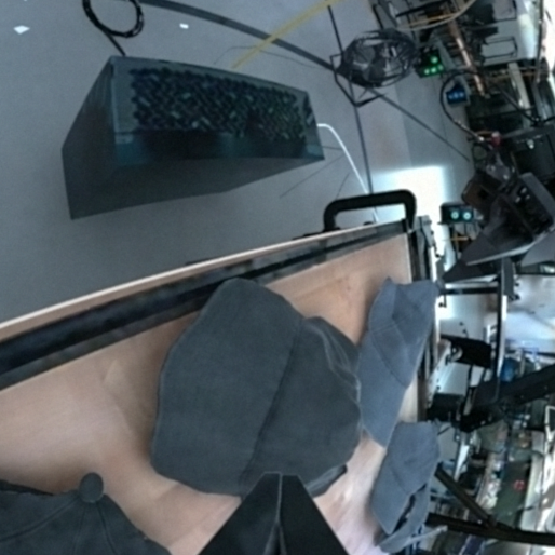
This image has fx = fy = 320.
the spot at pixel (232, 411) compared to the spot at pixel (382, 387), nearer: The spot at pixel (232, 411)
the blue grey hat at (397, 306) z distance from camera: 37cm
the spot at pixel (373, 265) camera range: 40cm
